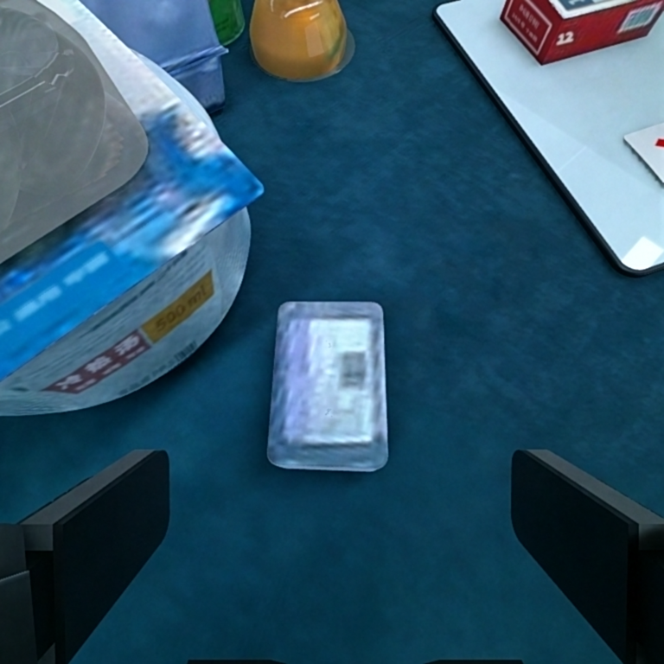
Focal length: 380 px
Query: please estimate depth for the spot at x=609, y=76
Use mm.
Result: 314 mm
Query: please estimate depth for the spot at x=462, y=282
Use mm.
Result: 251 mm
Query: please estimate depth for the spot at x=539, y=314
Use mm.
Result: 242 mm
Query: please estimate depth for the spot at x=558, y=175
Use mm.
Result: 276 mm
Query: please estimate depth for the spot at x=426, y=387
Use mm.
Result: 226 mm
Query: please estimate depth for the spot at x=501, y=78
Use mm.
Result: 315 mm
